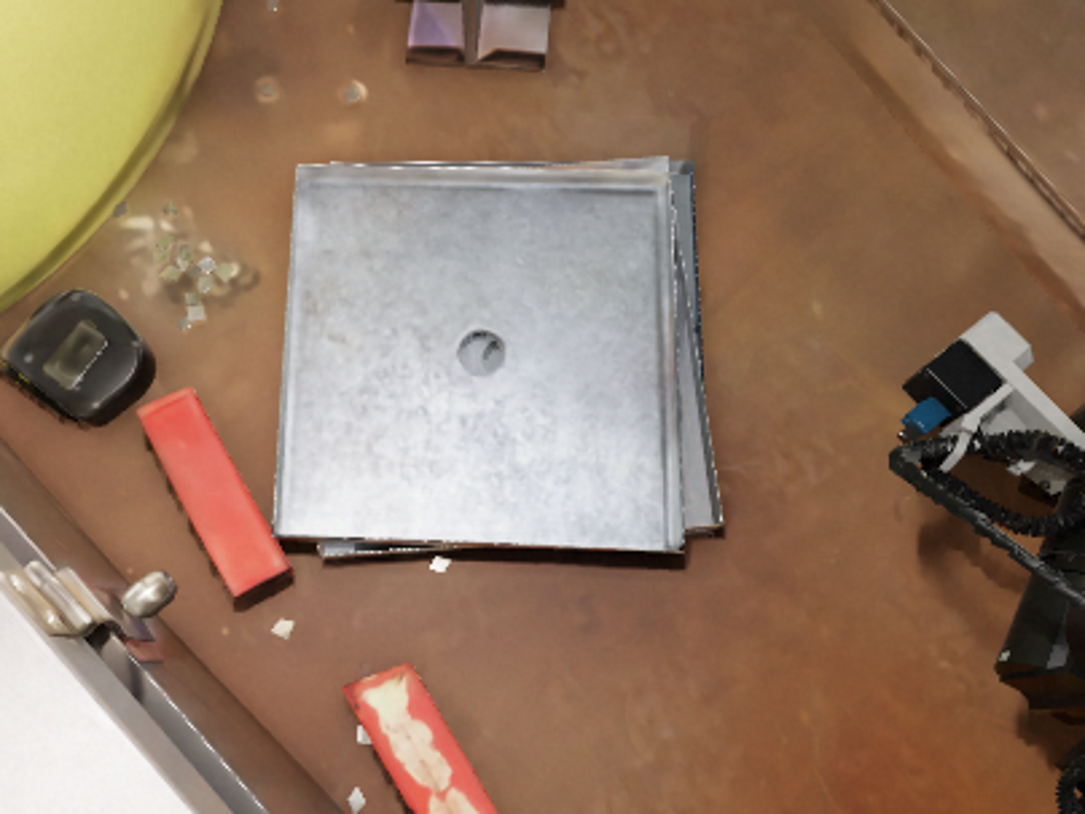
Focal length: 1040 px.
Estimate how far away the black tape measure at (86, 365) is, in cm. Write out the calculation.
Real span ≈ 8.3 cm
Edge pixels: (29, 316), (133, 405)
Span in pixels = √((133 - 29)² + (405 - 316)²) = 137 px
Depth = focal length · real span / span in pixels = 1040 · 8.3 / 137 = 63.0 cm
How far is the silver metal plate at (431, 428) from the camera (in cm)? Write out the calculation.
Real span ≈ 23.7 cm
Edge pixels: (282, 350), (679, 362)
Span in pixels = √((679 - 282)² + (362 - 350)²) = 397 px
Depth = focal length · real span / span in pixels = 1040 · 23.7 / 397 = 62.1 cm
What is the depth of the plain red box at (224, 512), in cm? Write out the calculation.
Real span ≈ 13.0 cm
Edge pixels: (160, 397), (265, 587)
Span in pixels = √((265 - 160)² + (587 - 397)²) = 217 px
Depth = focal length · real span / span in pixels = 1040 · 13.0 / 217 = 62.3 cm
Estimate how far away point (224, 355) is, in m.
0.662
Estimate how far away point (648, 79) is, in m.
0.689
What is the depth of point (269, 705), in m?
0.617
